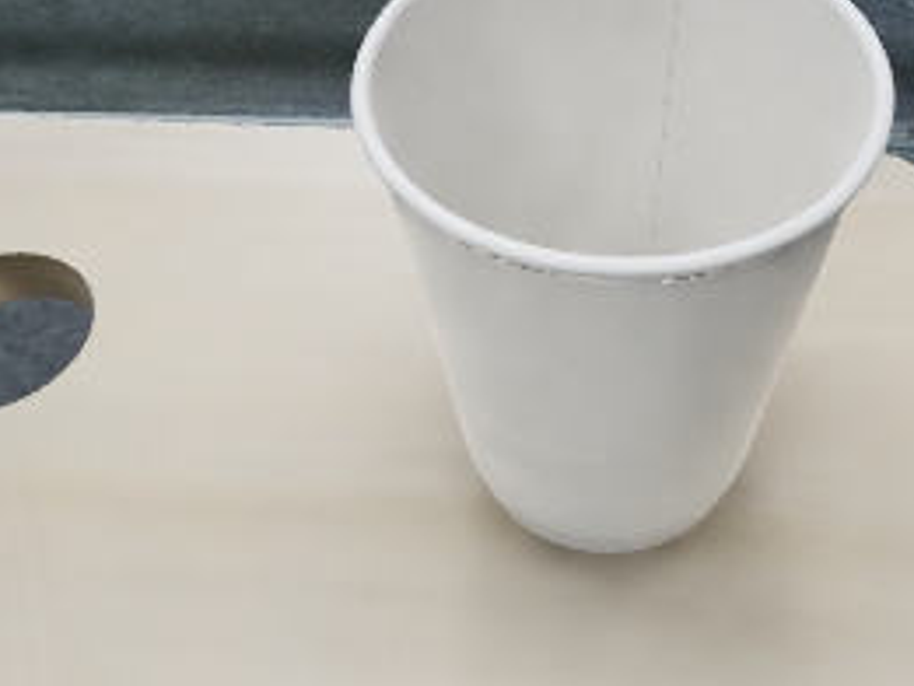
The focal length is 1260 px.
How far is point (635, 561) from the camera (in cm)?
27.3
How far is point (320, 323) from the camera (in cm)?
31.8
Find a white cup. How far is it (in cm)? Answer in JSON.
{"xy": [555, 113], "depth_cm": 26.2}
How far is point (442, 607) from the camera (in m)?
0.267
